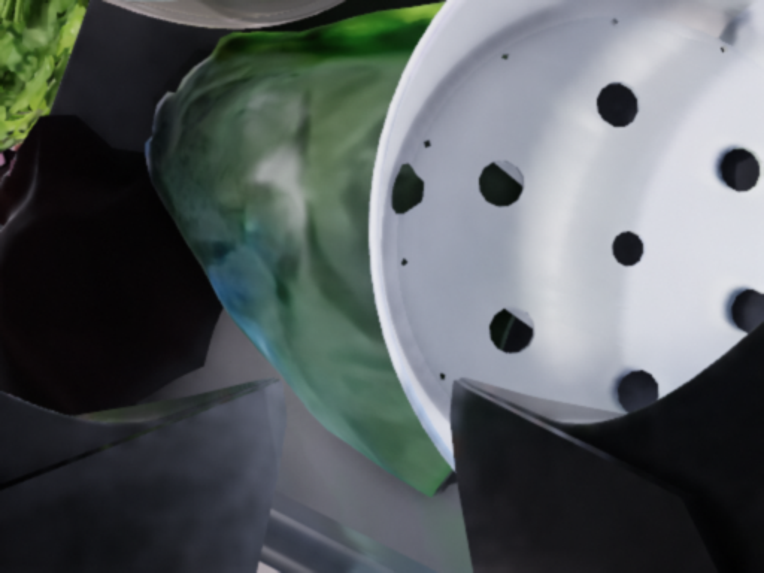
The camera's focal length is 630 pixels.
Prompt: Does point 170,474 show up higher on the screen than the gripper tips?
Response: No.

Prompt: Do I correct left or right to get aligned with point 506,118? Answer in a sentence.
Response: In this image, point 506,118 sits on the gripper's right.

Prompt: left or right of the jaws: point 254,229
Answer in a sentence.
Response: Compared with the jaws, point 254,229 is off to the left.

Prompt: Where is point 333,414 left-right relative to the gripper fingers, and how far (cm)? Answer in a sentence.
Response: The arm's lateral step to align the jaws with point 333,414 is 1.6 centimeters to the left.

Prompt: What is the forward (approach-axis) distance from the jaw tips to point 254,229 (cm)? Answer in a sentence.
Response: Ignoring sideways offset, point 254,229 is ahead of the fingertips along the approach axis by 10.2 centimeters.

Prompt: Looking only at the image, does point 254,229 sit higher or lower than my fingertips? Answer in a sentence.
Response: In the image, point 254,229 appears higher than the fingertips.

